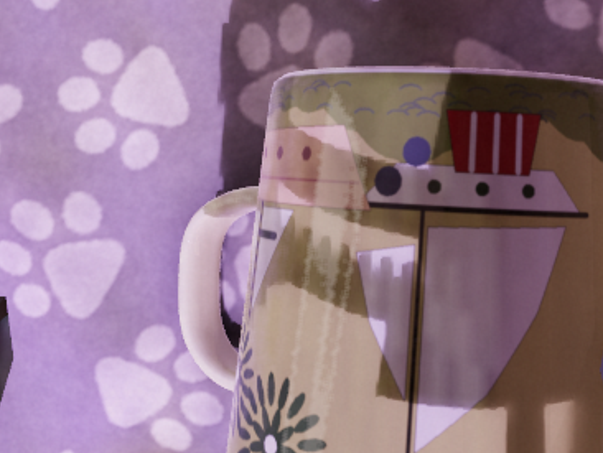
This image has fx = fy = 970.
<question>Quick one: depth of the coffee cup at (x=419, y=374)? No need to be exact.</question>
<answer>around 17 centimetres</answer>
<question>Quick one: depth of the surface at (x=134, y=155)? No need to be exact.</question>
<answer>around 26 centimetres</answer>
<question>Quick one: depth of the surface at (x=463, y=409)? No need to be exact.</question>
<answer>around 17 centimetres</answer>
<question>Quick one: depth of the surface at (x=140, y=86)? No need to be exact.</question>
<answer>around 26 centimetres</answer>
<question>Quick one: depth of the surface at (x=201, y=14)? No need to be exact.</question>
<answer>around 25 centimetres</answer>
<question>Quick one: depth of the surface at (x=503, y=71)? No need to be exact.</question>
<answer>around 17 centimetres</answer>
